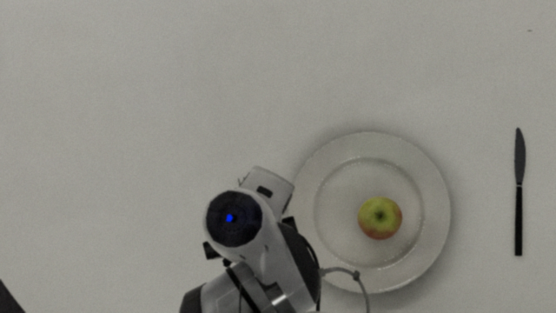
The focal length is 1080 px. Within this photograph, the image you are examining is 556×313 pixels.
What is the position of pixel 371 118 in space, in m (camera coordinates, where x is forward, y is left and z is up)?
(1.758, -0.151, 0.061)

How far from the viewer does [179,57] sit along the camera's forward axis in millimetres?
1801

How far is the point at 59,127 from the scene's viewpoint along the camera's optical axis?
1.799 metres

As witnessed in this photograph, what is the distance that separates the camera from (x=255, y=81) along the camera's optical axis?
1.784 m

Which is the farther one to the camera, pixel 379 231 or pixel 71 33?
pixel 71 33

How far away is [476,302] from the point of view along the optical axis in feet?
5.570

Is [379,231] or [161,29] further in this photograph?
[161,29]

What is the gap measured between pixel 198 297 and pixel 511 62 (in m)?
0.721

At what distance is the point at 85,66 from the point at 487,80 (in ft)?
2.179

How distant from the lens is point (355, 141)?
5.663 ft

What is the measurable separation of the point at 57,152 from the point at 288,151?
1.256 feet

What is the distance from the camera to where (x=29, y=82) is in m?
1.816

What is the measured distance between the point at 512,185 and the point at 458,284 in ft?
0.589

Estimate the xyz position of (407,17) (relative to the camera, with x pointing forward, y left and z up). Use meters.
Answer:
(1.781, -0.212, 0.228)

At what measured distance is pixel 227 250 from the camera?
1295 mm

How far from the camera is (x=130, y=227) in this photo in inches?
69.36

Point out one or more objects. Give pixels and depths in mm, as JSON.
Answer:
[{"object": "silver table knife", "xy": [519, 158], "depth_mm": 1726}, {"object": "apple", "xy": [372, 214], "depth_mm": 1655}]
